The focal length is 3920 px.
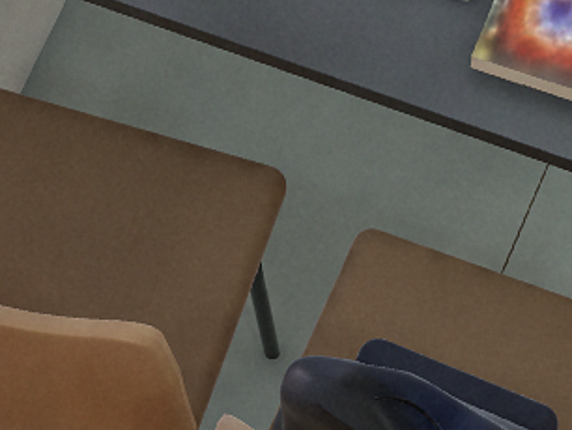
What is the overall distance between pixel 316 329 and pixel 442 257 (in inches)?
6.90

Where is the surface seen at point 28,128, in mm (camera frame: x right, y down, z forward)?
(-308, -104, 4694)

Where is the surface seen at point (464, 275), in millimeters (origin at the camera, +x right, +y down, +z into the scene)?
(210, 71, 4605)

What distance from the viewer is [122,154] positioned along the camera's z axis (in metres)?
4.678

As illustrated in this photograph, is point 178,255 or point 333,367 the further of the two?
point 178,255

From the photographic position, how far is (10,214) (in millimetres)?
4637

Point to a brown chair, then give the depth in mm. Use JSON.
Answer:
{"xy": [128, 328], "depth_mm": 4124}

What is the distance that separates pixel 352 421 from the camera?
4.059 meters

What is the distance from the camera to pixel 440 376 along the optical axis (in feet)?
14.278

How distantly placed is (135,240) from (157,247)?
0.028 metres

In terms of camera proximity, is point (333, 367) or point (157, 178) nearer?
point (333, 367)

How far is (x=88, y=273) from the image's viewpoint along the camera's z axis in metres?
4.600

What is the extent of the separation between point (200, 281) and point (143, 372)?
1.271 feet

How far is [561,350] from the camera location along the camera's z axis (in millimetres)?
4559

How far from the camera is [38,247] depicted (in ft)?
15.144

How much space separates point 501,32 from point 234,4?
31.2 centimetres

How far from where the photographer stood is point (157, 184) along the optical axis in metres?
4.659
